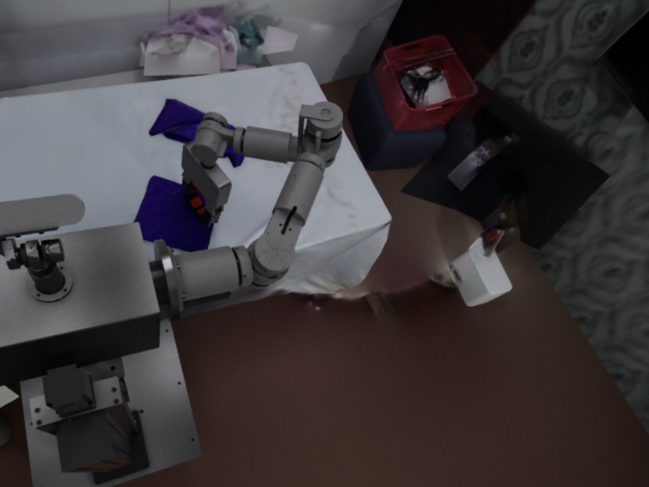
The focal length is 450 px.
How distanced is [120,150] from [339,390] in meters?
1.438

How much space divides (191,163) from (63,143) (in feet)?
1.682

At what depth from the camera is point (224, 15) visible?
2.211 m

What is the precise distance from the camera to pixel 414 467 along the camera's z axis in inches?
83.32

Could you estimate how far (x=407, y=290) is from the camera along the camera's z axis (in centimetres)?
255.2

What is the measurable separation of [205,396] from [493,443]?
146.8cm

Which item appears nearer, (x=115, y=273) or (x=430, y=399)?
(x=115, y=273)

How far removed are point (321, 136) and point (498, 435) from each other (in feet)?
6.639

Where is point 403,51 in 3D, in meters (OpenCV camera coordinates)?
(0.433, -1.071, 2.668)

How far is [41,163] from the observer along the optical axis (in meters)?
1.377

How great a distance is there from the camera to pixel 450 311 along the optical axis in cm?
258.3

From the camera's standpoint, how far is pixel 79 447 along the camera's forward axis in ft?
2.265

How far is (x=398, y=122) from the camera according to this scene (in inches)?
100.29

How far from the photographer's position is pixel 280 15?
2400 mm

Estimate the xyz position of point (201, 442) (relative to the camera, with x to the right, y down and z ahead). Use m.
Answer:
(-0.526, 0.853, 1.847)

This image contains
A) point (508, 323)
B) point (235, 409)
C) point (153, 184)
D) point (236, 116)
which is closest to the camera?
point (153, 184)

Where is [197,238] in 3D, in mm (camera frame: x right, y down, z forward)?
(-413, -15, 1437)

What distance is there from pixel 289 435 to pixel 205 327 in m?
0.629

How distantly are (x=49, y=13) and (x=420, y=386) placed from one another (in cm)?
233.0

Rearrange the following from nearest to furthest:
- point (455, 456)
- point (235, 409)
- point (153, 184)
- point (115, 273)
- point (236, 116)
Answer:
point (115, 273) < point (153, 184) < point (236, 116) < point (235, 409) < point (455, 456)

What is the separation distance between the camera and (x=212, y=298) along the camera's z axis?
0.934 m

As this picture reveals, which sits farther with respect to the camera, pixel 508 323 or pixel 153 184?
pixel 508 323

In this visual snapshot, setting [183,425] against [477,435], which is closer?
[183,425]
